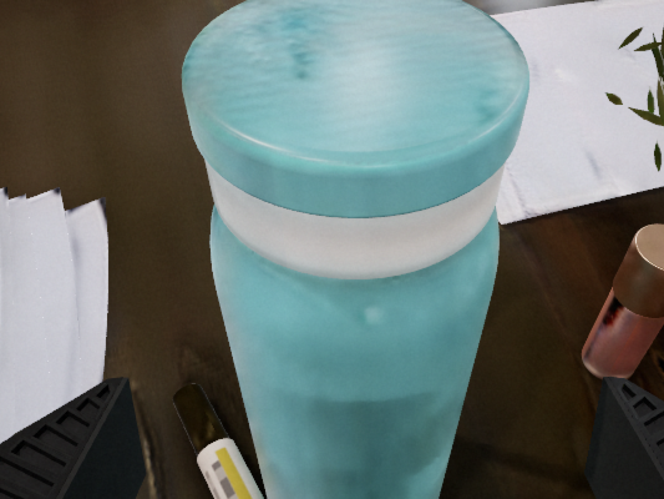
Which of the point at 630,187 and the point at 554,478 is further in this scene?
the point at 630,187

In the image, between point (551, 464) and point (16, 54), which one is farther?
point (16, 54)

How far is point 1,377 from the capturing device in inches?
11.44

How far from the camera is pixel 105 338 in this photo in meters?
0.30

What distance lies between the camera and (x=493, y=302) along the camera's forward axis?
0.33 meters

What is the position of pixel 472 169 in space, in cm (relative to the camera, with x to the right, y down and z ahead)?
(2.3, -1.3, 10.3)

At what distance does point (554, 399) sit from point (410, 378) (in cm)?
17.5

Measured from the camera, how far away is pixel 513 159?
15.71 inches

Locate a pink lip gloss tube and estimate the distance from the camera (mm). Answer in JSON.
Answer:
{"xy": [617, 328], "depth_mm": 267}

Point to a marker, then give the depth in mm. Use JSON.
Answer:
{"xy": [221, 472], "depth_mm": 250}

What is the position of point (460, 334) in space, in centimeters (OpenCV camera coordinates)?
(2.8, 1.9, 13.8)

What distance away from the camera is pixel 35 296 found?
320mm

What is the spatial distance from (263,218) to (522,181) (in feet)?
0.99

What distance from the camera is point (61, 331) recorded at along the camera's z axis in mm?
307

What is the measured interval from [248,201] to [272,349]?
0.128 ft

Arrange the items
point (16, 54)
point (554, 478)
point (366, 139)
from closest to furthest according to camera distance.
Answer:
point (366, 139)
point (554, 478)
point (16, 54)

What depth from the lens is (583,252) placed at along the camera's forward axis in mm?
348

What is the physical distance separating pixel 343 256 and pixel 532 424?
0.664 ft

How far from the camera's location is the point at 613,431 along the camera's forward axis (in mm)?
127
